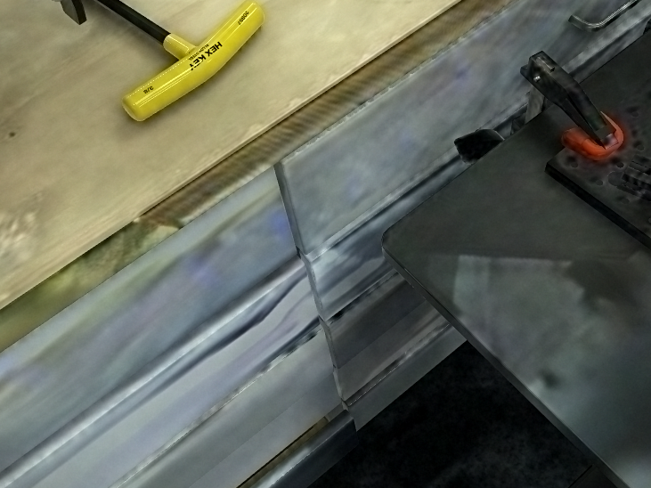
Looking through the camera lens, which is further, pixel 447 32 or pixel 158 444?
pixel 158 444

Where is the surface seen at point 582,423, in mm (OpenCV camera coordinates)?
(177, 124, 474)

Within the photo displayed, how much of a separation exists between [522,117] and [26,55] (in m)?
0.444

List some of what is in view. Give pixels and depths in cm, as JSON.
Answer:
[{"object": "yellow wrench", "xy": [246, 22], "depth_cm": 51.5}]

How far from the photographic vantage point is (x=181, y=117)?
0.500 metres

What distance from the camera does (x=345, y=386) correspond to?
96.7cm

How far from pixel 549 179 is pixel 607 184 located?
0.150 feet

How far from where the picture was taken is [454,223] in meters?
0.568

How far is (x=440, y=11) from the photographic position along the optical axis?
1.732ft

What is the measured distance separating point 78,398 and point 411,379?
2.210ft

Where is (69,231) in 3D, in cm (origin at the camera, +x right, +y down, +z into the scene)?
(-17.2, -0.8, 45.7)

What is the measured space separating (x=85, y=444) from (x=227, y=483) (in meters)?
0.359

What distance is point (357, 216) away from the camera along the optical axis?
26.10 inches

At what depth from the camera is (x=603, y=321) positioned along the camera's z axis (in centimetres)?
51.0

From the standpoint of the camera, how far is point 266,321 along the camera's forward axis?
676mm

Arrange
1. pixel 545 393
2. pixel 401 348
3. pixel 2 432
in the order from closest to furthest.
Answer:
pixel 545 393 → pixel 2 432 → pixel 401 348

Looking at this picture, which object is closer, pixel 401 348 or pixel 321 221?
pixel 321 221

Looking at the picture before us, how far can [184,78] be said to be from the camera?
1.620ft
